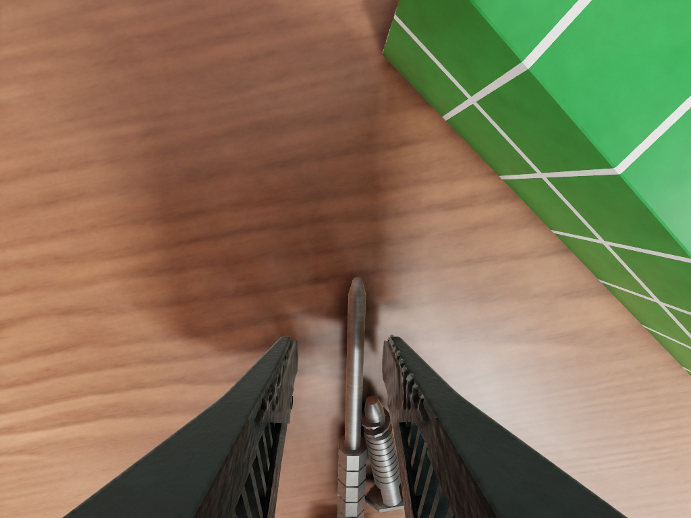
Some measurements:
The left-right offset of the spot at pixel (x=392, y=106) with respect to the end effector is 16 millimetres to the right.
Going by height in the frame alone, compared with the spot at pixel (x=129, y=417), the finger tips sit higher.
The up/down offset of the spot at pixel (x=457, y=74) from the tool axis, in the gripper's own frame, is 76 millimetres up.
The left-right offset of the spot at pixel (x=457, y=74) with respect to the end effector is 27 millimetres to the right.
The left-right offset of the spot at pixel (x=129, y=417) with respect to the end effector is 82 millimetres to the left.
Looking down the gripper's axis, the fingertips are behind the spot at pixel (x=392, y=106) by 30 millimetres.
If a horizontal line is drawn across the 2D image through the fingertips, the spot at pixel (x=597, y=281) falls above it.
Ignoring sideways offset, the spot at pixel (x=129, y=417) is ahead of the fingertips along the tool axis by 5 millimetres.
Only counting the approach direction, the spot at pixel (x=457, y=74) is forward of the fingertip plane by 7 millimetres.
